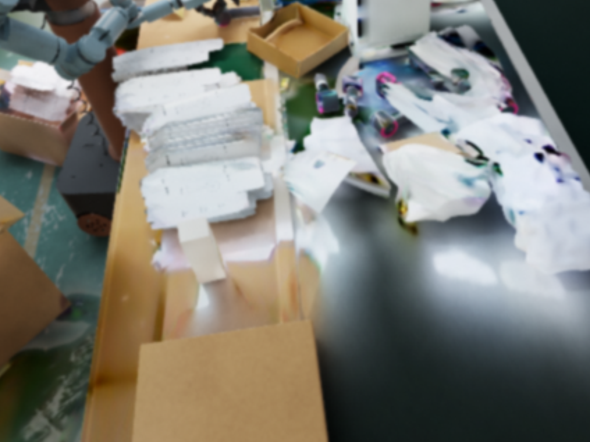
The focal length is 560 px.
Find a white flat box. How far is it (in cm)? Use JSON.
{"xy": [157, 56], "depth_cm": 173.6}
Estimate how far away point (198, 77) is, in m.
1.574
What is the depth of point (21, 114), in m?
2.665
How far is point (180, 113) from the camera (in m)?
1.458
